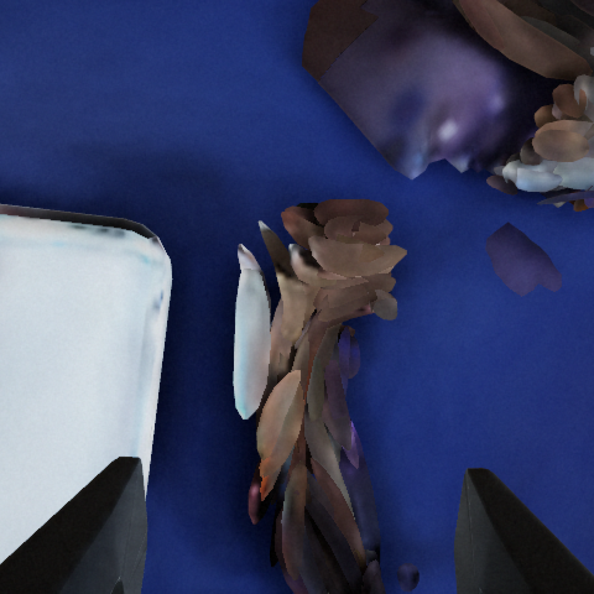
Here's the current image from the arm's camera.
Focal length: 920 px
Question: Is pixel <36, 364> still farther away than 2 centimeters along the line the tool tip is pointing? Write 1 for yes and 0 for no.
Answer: 1

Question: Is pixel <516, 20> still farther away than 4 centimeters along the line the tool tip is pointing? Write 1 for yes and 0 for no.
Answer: 1

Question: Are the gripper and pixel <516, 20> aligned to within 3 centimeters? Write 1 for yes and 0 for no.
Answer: 0

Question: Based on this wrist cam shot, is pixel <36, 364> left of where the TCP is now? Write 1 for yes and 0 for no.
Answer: 1

